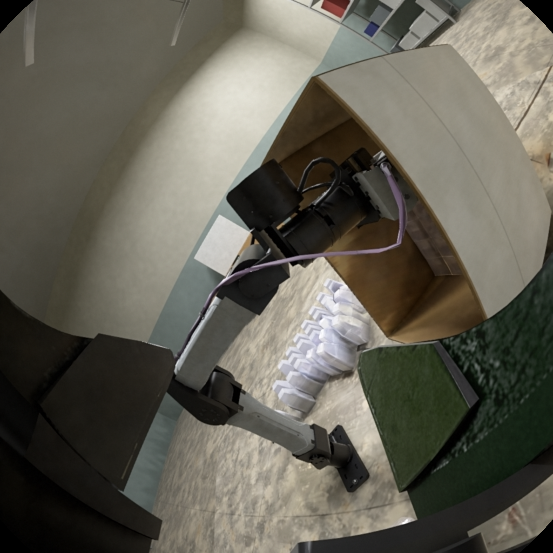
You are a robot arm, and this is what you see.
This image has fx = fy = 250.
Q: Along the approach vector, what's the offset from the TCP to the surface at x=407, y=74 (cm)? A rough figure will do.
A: around 18 cm
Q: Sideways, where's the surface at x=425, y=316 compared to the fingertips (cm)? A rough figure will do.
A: right by 29 cm
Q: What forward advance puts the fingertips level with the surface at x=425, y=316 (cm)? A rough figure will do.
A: around 27 cm
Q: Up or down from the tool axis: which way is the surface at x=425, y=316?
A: down
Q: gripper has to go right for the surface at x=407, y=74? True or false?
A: true
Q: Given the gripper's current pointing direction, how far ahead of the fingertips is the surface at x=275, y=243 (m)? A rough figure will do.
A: around 0.20 m
